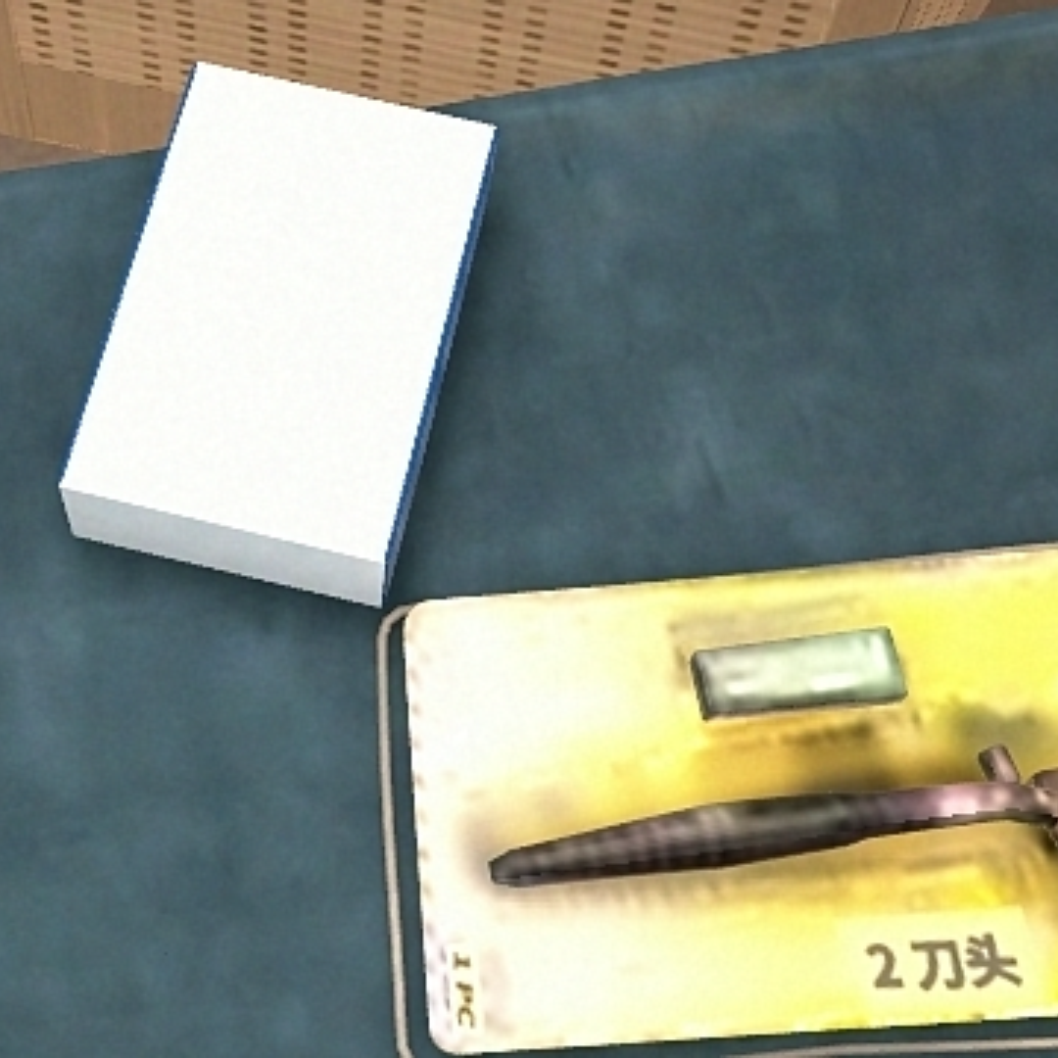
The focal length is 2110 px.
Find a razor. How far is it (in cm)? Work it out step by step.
Location: (1030, 771)
Opposite edges: (825, 564), (855, 1028)
Apparent span = sqrt((855 - 825)**2 + (1028 - 564)**2) = 465 px
Real span ~ 9.2 cm
Depth = focal length * real span / apparent span = 2110 * 9.2 / 465 = 41.7 cm
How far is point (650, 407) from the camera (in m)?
0.446
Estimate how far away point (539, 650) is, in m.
0.420
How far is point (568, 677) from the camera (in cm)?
41.8
